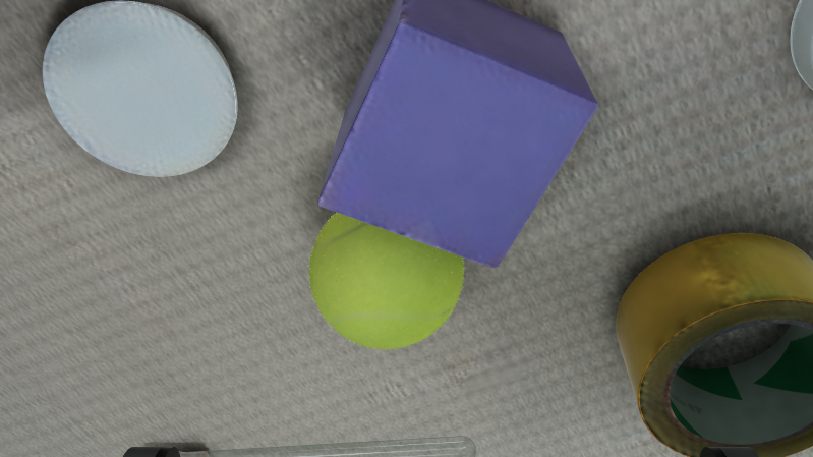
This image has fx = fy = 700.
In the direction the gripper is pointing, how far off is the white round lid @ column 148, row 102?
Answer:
about 177 mm
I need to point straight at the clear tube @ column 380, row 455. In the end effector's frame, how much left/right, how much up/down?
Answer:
left by 29 mm, down by 231 mm
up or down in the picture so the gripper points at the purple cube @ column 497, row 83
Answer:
up
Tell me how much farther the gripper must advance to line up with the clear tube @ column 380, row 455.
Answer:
about 176 mm
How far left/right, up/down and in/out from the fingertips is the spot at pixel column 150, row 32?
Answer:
left by 108 mm, up by 15 mm, forward by 176 mm
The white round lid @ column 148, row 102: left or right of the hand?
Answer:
left
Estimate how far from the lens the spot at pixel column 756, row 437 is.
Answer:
about 332 mm
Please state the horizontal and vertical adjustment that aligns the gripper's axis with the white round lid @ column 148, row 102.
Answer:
left by 115 mm, down by 15 mm
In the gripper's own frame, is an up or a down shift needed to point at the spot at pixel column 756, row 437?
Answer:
down
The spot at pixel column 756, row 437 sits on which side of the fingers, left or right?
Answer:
right
